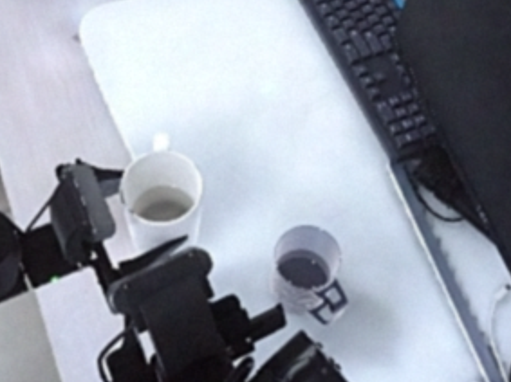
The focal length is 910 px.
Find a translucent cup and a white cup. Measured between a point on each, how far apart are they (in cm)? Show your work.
Translucent cup: at (309, 249), depth ≈ 108.6 cm
White cup: at (152, 193), depth ≈ 98.8 cm
Gap across the image ≈ 18.6 cm
Depth gap = 108.6 − 98.8 = 9.8 cm
Distance = √(gap across the image² + depth gap²) = √(18.6² + 9.8²) = 21.0 cm
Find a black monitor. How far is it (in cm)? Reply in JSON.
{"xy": [508, 42], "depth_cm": 93.7}
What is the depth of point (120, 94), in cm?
120.6
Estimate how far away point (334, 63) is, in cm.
127.9
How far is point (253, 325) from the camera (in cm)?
74.1
